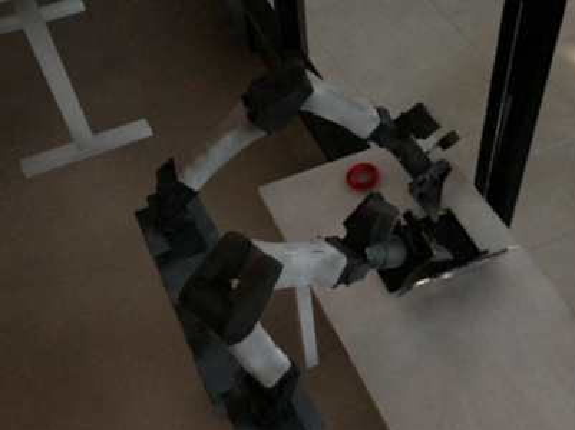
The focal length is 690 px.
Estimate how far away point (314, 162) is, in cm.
269.6
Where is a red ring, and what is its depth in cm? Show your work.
Location: (353, 171)
Opposite edges: (348, 183), (377, 169)
Size in pixels = √((377 − 348)² + (183 − 169)²) = 32 px
True size ≈ 7.8 cm
Depth = focal length × true size / size in pixels = 690 × 7.8 / 32 = 168.2 cm
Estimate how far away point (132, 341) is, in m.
2.21
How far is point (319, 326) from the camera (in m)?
2.25
